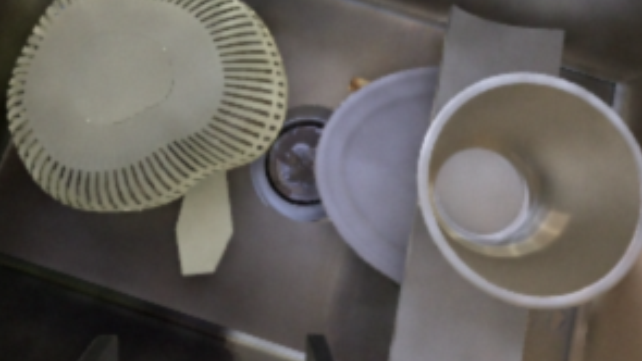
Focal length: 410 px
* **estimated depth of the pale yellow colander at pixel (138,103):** 24.2 centimetres
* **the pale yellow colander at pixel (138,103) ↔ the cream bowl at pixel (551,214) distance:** 31.9 centimetres
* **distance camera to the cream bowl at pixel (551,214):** 35.5 centimetres
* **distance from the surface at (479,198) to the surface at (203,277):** 24.1 centimetres
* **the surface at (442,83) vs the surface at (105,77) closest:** the surface at (105,77)
